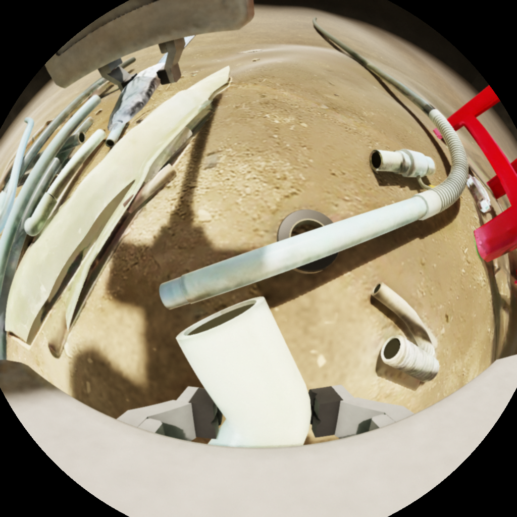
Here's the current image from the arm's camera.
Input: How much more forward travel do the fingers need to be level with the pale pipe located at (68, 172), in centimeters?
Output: The pale pipe located at (68, 172) is 10.6 centimeters ahead.
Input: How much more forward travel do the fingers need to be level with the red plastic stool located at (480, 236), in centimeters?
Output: The red plastic stool located at (480, 236) is 10.2 centimeters ahead.
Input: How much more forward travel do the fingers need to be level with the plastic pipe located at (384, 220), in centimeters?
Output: The plastic pipe located at (384, 220) is 8.2 centimeters ahead.
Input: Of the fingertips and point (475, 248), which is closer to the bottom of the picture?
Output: The fingertips are nearer the bottom of the picture than point (475, 248).
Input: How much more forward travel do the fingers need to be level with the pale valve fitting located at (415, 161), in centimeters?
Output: The pale valve fitting located at (415, 161) is 8.2 centimeters ahead.
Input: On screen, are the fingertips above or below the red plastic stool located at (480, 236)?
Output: The fingertips appear below the red plastic stool located at (480, 236) in the photo.
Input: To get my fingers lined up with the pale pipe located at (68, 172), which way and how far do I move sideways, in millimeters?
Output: Should be 358 millimeters to the left.
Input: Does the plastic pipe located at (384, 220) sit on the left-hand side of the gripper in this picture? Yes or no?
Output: no
